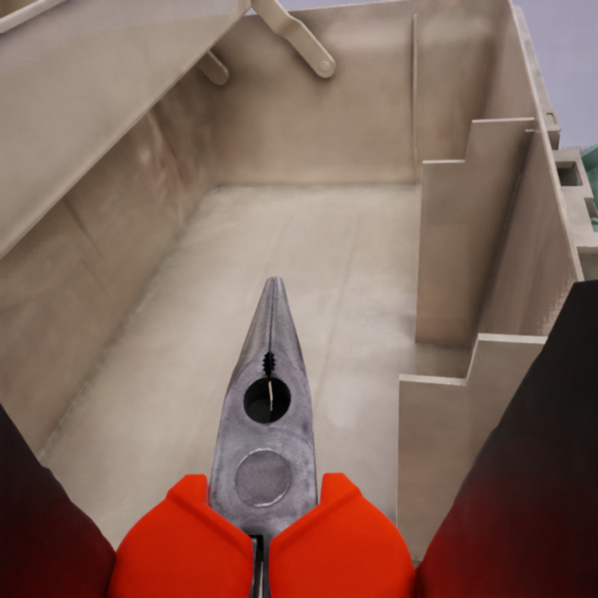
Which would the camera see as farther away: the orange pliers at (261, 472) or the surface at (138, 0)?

It's the surface at (138, 0).

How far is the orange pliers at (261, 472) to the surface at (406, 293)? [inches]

I get 8.1 inches.

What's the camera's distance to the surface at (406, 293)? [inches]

Close to 11.1 inches.

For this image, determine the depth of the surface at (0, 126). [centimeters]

Roughly 13.5 centimeters from the viewpoint.

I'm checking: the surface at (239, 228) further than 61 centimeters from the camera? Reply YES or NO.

NO

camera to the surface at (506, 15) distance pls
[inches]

10.8 inches.

